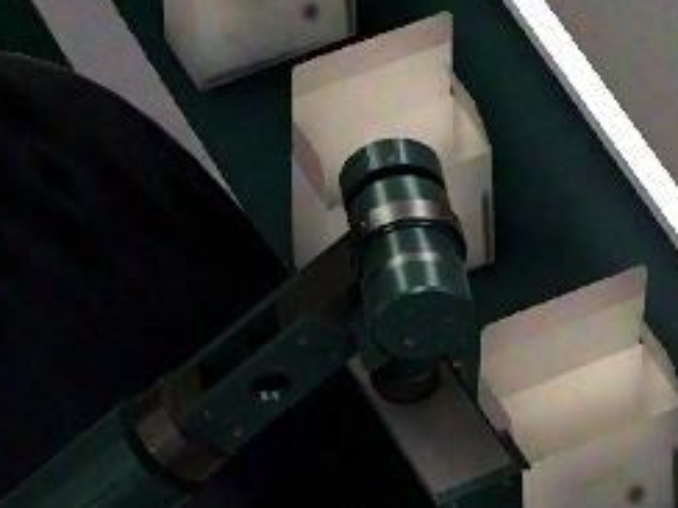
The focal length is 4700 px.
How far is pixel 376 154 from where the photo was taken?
206.1cm

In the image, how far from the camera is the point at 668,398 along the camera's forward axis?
2517 millimetres

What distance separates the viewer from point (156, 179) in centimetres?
266.0

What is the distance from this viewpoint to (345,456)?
224.2 cm

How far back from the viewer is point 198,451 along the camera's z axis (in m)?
2.094

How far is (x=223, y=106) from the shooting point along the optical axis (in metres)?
2.779

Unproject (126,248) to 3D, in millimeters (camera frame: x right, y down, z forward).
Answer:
(-116, -3, 2572)

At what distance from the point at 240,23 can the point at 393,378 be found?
654mm

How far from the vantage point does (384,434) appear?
7.082 ft

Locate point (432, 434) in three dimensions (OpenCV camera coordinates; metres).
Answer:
(0.043, 0.082, 2.148)

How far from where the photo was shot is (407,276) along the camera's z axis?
201.1 centimetres

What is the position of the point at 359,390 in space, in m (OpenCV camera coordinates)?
(0.010, 0.063, 2.172)

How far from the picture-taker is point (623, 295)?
247.9 centimetres
